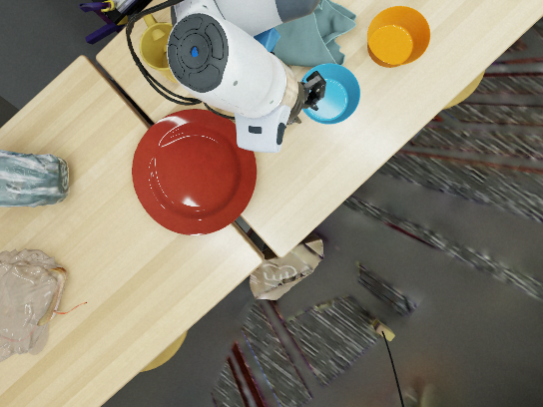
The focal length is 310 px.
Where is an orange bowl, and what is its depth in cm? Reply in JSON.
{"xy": [390, 46], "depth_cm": 64.5}
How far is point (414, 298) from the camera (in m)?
1.557
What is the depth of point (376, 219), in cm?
157.5
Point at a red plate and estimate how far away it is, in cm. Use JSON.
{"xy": [207, 169], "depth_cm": 65.5}
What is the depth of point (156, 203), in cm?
64.6
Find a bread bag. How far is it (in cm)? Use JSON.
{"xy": [19, 179], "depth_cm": 58.0}
